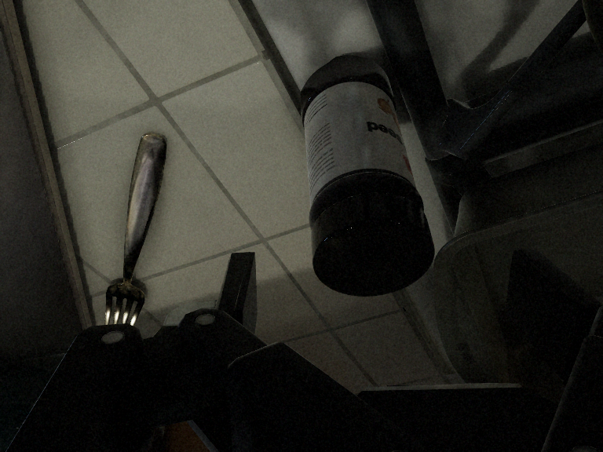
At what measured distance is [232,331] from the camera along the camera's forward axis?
0.364 feet

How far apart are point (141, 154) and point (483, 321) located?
0.694 ft

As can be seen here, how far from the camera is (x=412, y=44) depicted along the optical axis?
0.24 metres

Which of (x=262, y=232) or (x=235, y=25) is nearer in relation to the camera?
(x=235, y=25)

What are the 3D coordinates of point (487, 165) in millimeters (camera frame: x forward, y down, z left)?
(340, -39, -119)

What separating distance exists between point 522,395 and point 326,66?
18.5 cm

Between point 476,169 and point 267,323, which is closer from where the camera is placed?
point 476,169

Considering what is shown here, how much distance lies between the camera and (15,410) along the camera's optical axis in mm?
352

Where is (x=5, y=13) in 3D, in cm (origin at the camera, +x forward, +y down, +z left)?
(20.9, -8.3, 11.6)

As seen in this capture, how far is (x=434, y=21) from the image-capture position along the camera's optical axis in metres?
0.26

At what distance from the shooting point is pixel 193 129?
268 millimetres

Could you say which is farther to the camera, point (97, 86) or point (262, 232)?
point (262, 232)

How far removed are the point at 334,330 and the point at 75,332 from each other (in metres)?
0.18

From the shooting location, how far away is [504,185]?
262 mm

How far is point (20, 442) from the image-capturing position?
0.08 meters

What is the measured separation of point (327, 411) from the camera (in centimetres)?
8.2

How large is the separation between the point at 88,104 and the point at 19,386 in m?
0.22
